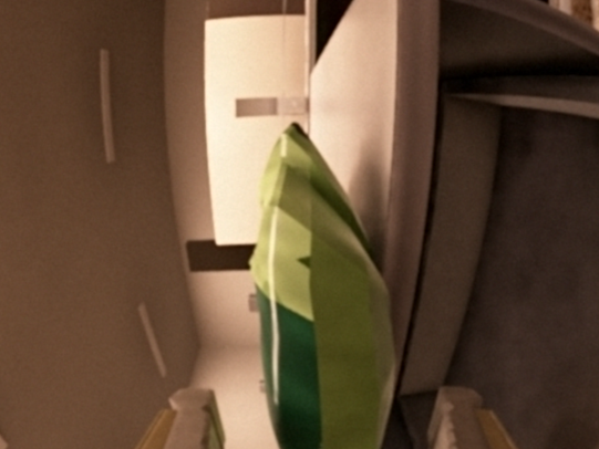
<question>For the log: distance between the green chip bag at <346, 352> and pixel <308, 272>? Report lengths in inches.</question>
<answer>1.1</answer>
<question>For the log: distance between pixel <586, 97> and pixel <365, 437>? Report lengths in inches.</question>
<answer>9.1</answer>
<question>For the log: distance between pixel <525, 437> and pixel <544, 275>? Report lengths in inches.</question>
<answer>7.9</answer>
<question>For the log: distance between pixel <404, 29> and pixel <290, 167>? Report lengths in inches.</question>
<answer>3.3</answer>
